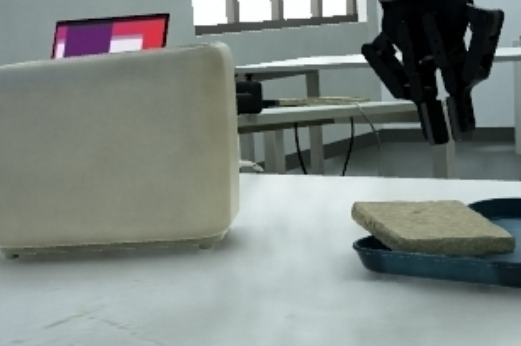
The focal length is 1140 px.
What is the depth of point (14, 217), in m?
0.960
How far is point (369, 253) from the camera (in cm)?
81.9
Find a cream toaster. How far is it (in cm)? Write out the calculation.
Pixel: (158, 153)
Opposite edges: (89, 54), (108, 248)
Span in the image = sqrt((108 - 89)**2 + (248 - 54)**2) = 195 px
Real span ~ 16.3 cm
Depth = focal length * real span / span in the image = 1140 * 16.3 / 195 = 95.3 cm
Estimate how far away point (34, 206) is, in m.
0.956
